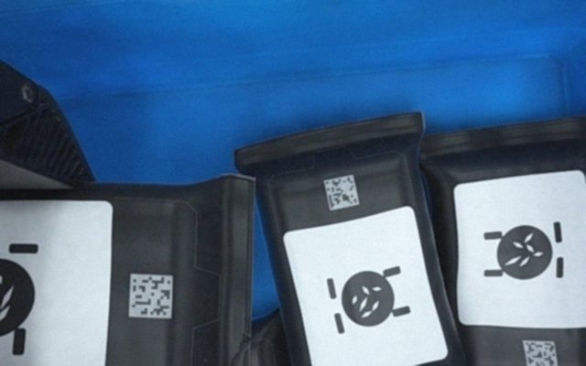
**Question:** Depth reading at pixel (387, 293)?
**Answer:** 0.223 m

**Question:** Depth reading at pixel (84, 112)?
**Answer:** 0.272 m

**Question:** Depth reading at pixel (211, 168)?
**Answer:** 0.268 m

**Question:** Depth reading at pixel (41, 363)?
**Answer:** 0.154 m

